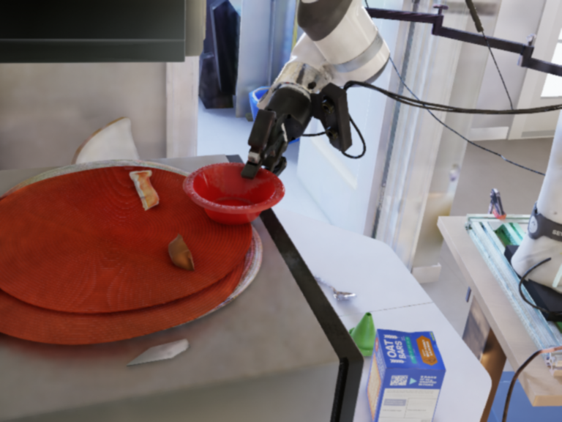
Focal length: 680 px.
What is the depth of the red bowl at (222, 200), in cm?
98.5
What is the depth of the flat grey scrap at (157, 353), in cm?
77.2
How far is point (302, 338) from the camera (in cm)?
82.3
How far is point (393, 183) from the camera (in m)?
2.49
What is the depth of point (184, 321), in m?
0.81
